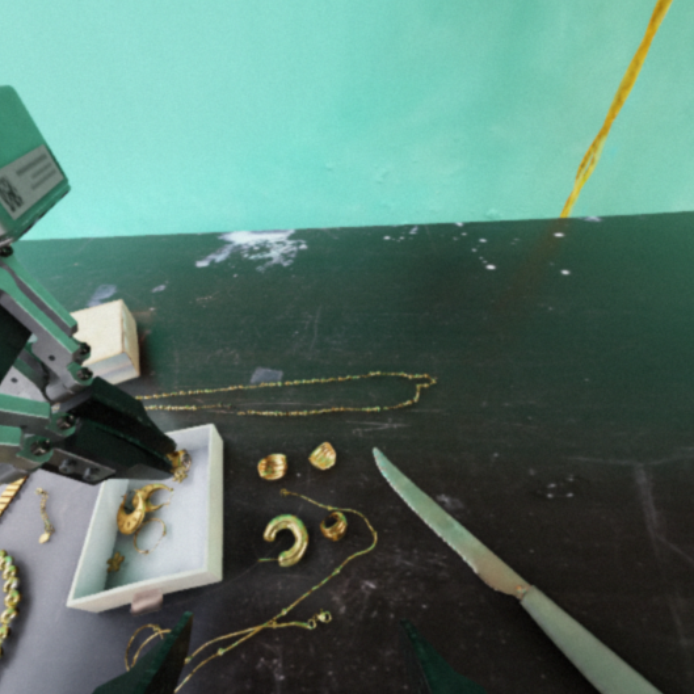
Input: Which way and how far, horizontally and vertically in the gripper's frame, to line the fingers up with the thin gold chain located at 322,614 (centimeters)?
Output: Go 1.1cm right and 2.6cm down.
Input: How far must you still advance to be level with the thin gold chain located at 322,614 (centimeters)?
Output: Still 3.6cm.
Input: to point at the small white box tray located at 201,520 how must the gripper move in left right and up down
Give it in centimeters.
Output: It needs 6.0cm left and 0.4cm up.
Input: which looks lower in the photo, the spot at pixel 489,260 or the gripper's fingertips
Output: The gripper's fingertips are lower in the photo.
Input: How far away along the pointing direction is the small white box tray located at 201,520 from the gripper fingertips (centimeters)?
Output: Estimated 6.9cm.
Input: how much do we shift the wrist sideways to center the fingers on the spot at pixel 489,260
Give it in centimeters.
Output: 22.4cm right, approximately.
